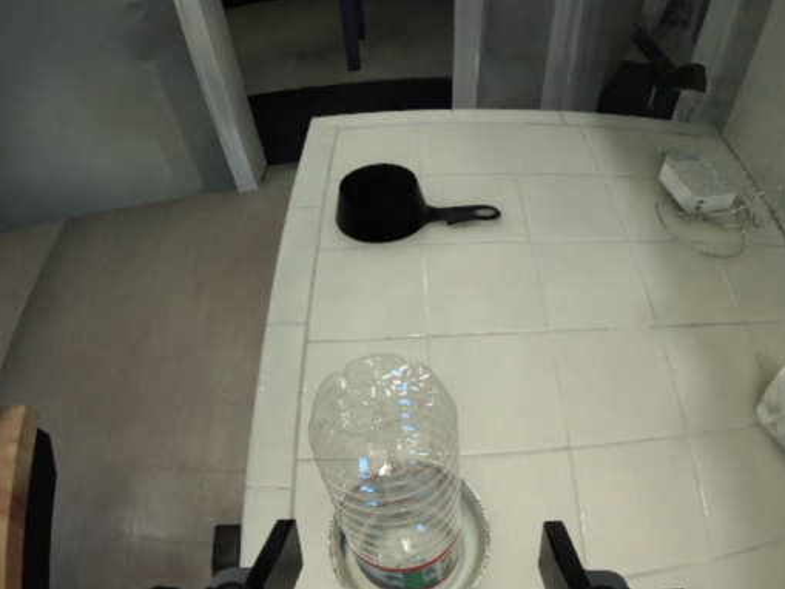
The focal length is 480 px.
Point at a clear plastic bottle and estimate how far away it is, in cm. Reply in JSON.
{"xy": [395, 535], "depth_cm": 19.7}
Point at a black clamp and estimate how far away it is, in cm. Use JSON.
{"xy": [660, 76], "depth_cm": 60.4}
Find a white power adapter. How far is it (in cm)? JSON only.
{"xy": [708, 193], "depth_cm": 48.1}
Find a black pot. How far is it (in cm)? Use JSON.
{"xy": [392, 190], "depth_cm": 45.9}
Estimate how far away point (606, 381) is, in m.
0.400
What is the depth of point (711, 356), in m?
0.410
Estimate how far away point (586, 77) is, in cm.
142.3
